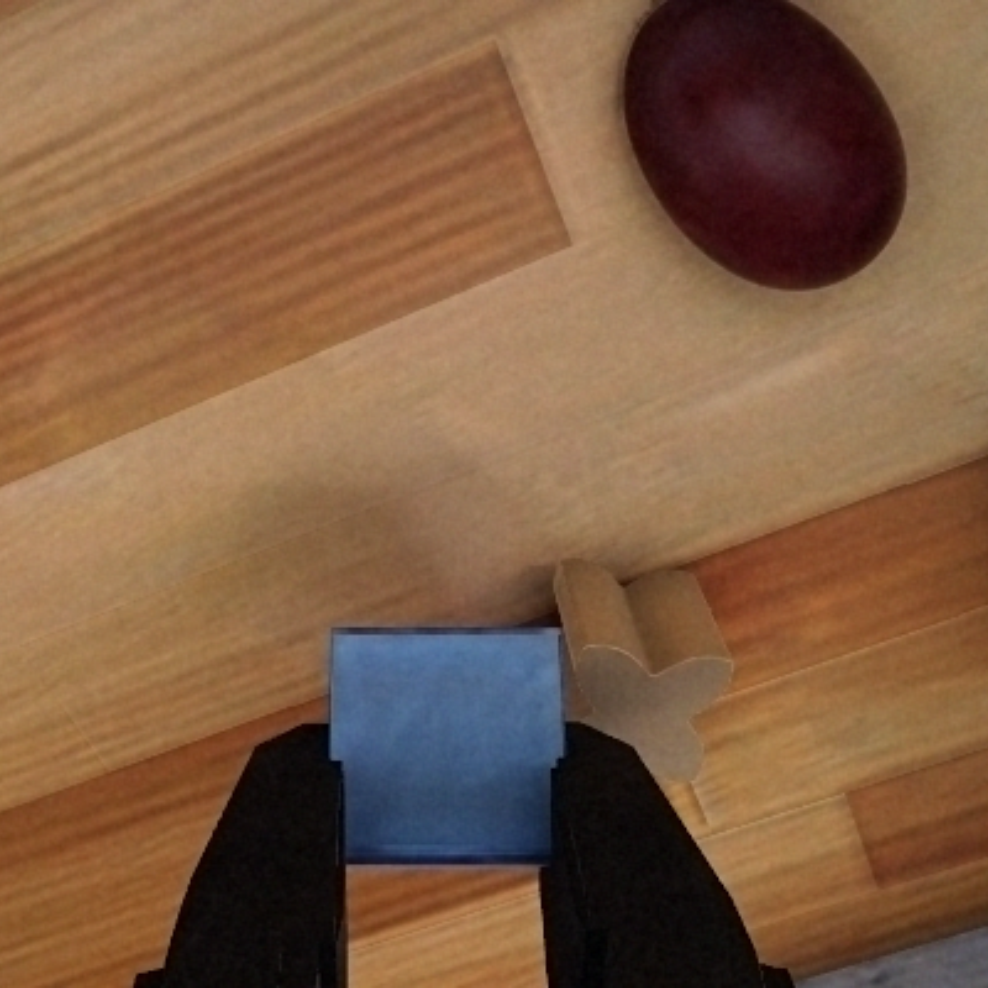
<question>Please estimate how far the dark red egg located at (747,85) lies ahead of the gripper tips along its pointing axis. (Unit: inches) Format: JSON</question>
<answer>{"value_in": 1.7}</answer>
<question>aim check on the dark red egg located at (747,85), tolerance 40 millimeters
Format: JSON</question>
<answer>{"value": false}</answer>
